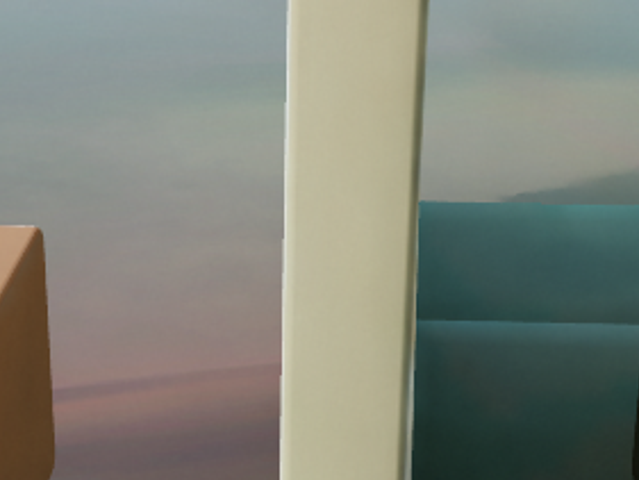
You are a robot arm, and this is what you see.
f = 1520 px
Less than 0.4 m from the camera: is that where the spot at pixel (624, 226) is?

yes

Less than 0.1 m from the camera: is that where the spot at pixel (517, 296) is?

no

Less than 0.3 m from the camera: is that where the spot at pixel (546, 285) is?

yes

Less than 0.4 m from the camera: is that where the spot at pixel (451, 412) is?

yes

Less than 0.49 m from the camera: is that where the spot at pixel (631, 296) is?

yes

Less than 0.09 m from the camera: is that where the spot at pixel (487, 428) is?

no

